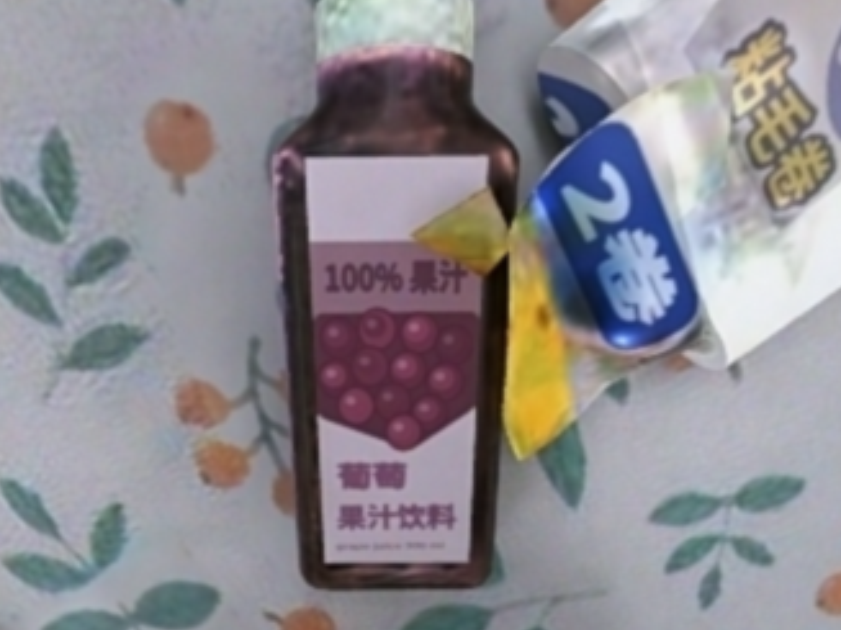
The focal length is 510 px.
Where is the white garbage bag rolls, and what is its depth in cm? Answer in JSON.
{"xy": [718, 140], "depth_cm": 11.2}
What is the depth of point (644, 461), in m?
0.19
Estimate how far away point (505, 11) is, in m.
0.15
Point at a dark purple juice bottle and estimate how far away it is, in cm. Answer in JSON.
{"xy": [387, 510], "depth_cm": 14.9}
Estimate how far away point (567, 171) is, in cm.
11.6
